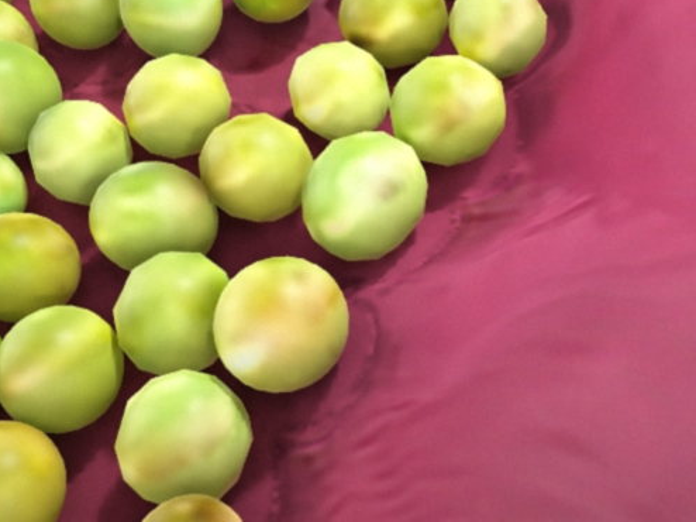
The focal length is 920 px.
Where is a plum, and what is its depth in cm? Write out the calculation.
Position in the image: (140, 208)
Edge pixels: (90, 226), (212, 200)
Span in pixels = sqrt((212 - 90)**2 + (226 - 200)**2) = 125 px
True span ~ 3.6 cm
Distance = focal length * true span / span in pixels = 920 * 3.6 / 125 = 26.5 cm
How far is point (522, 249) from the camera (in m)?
0.240
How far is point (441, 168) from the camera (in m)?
0.293
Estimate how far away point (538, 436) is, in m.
0.200
